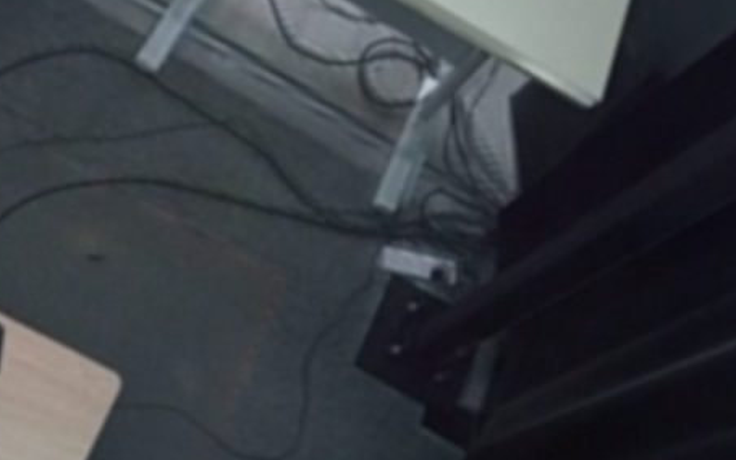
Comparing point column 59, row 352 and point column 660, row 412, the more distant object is point column 660, row 412.
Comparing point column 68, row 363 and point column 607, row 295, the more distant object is point column 607, row 295.
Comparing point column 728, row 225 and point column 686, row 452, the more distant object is point column 728, row 225.
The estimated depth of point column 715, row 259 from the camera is 7.5 feet.
